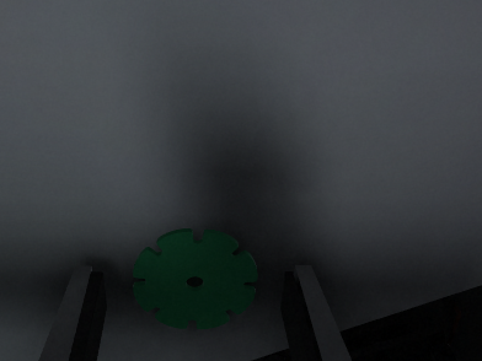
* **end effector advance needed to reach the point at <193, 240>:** 0.5 centimeters
